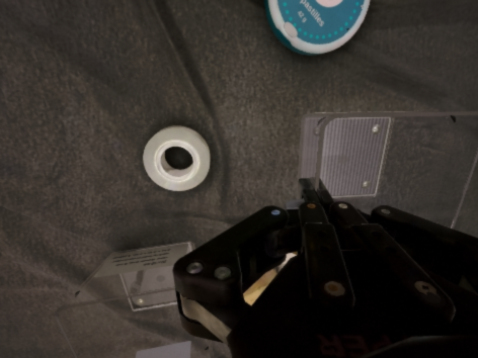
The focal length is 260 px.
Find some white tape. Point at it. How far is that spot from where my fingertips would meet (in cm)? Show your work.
Where the fingertips would meet: pixel (308, 191), depth ≈ 17.1 cm
White tape: pixel (166, 175), depth ≈ 21.4 cm
Ahead = object depth - fingertip depth = 21.4 - 17.1 = 4.3 cm
Right of the fingertips ≈ -11.0 cm
Down from the fingertips ≈ -1.2 cm
Total distance = √(ahead² + right² + down²) = √(4.3² + (-11.0)² + (-1.2)²) = 11.9 cm
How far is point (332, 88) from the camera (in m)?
0.230
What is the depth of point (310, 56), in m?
0.217
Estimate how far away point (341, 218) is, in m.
0.114
